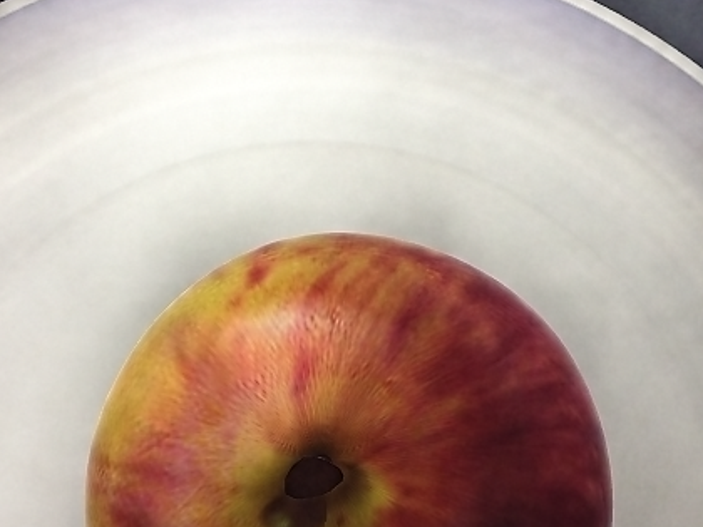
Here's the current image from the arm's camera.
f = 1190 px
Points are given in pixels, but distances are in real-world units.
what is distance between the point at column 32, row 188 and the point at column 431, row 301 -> Around 4.0 inches.
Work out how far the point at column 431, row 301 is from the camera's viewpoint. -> Around 5.6 inches.
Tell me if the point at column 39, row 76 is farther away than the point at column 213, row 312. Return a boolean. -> True
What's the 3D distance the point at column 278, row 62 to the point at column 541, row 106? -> Around 1.9 inches.
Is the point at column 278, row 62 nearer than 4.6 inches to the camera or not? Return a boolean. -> False
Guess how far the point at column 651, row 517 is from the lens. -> Around 7.8 inches.
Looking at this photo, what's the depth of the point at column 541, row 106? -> Around 8.6 inches.
